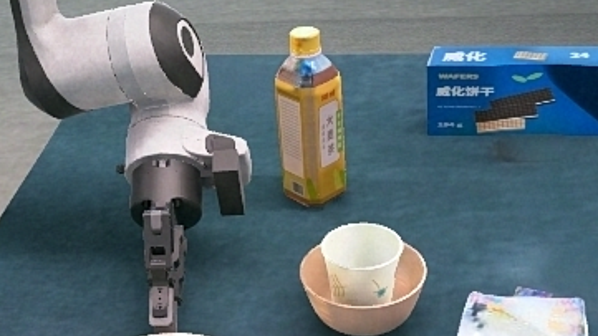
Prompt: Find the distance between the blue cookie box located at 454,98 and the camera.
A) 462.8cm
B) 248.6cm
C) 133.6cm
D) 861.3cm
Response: C

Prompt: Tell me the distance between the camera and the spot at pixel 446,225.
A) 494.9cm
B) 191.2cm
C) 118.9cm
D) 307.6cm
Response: C

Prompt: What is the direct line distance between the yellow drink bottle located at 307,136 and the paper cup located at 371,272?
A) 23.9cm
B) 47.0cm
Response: A

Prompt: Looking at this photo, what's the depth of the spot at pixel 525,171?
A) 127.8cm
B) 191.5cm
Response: A

